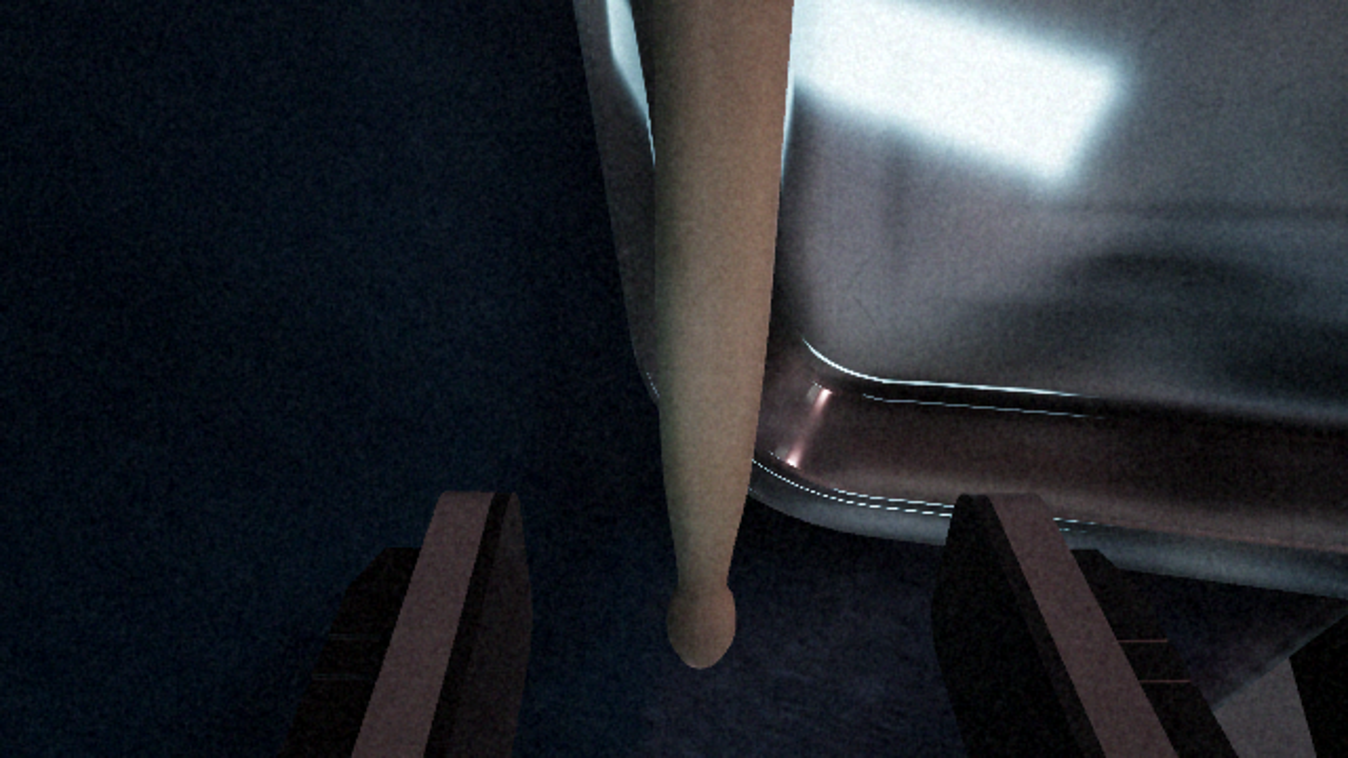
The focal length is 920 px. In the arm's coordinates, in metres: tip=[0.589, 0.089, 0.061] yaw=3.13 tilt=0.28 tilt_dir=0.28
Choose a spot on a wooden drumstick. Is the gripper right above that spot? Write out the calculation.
Wooden drumstick: at (731, 268)
Where the gripper would land: (835, 235)
Gap right in the image ≈ -0.011 m
Gap up in the image ≈ 0.009 m (as if seen from straight overhead; perspective puts the point's pixel below the landing spot)
Image right, in the arm's axes = (cos(yaw), sin(yaw)) = (cos(3.13), sin(3.13)) = (-1.000, 0.012)
Image up, in the arm's axes = (-sin(yaw), cos(yaw)) = (-0.012, -1.000)
Move = gap right × image right + gap up × image up = -0.011 × (-1.000, 0.012) + 0.009 × (-0.012, -1.000) = (0.011, -0.009) m
Goal = tip + move = (0.589, 0.089) + (0.011, -0.009) = (0.600, 0.080) m
Length of the move = √(0.011² + (-0.009)²) = 0.014 m
Lined up (within 0.02 m)? 0.014 < 0.02, so yes
